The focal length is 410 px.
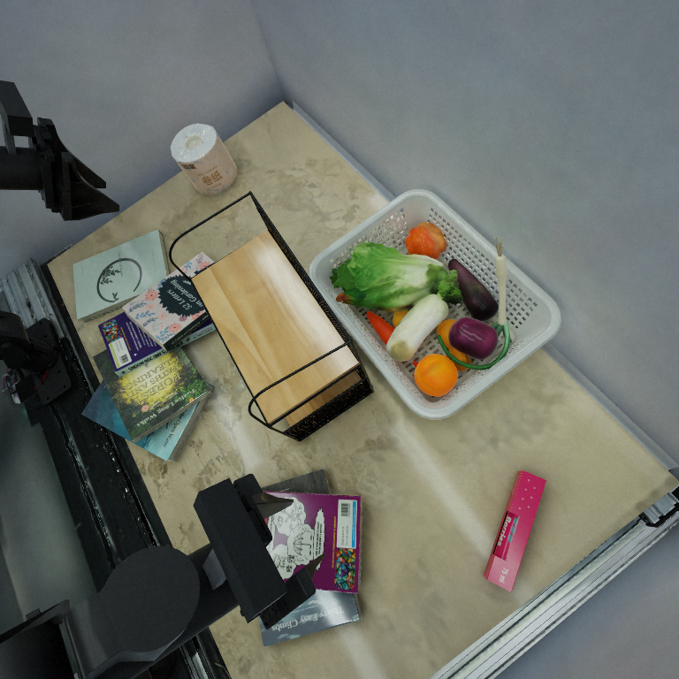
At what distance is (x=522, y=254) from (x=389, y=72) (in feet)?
1.112

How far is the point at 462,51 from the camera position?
0.469 m

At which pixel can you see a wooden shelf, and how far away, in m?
(304, 383), 0.575 m

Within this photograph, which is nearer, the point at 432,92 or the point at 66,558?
the point at 432,92

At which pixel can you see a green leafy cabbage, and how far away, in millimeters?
(404, 284), 678 millimeters

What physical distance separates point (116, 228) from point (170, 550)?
0.919 metres

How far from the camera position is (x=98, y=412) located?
2.567ft

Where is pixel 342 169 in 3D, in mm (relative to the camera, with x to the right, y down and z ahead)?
(7, -380, 914)

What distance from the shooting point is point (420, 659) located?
578mm

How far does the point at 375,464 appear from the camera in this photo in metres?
0.681

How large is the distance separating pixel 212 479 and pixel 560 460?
1.890 feet

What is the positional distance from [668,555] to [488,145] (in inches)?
23.85

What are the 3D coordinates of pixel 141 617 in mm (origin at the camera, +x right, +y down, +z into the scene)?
(-119, 166, 244)

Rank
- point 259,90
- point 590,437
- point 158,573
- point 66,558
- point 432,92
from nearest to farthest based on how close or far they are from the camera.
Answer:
point 158,573 → point 432,92 → point 590,437 → point 66,558 → point 259,90

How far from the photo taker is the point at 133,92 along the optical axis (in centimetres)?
85.6

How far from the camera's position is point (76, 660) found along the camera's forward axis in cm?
25.3

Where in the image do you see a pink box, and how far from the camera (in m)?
(506,555), 0.574 m

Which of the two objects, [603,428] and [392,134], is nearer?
[603,428]

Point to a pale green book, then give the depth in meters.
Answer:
(106, 274), 0.909 meters

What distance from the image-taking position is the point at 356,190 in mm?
886

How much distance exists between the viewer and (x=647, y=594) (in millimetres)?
515
